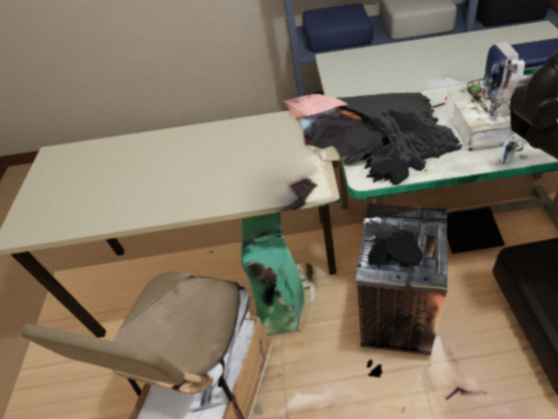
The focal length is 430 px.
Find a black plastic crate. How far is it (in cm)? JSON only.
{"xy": [406, 324], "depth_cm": 161.0}
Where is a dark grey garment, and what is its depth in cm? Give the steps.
Pixel: (337, 139)
Edge pixels: (307, 147), (372, 126)
Size in the image = √((372 - 307)² + (147 - 126)²) = 68 px
Real size ≈ 25.3 cm
Distance = focal length · real size / size in the image = 430 · 25.3 / 68 = 160.0 cm
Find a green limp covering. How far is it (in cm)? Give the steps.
Pixel: (274, 278)
Edge pixels: (249, 280), (296, 266)
Size in the image = √((296 - 249)² + (280 - 266)²) = 49 px
Real size ≈ 18.5 cm
Distance = focal length · real size / size in the image = 430 · 18.5 / 49 = 162.3 cm
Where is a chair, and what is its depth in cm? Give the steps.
Pixel: (165, 348)
Edge pixels: (134, 389), (177, 271)
Size in the image = √((177 - 134)² + (389 - 271)²) = 126 px
Real size ≈ 43.7 cm
Distance = focal length · real size / size in the image = 430 · 43.7 / 126 = 149.1 cm
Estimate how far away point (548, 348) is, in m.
1.51
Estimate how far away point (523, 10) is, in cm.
218.2
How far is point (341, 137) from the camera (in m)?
1.57
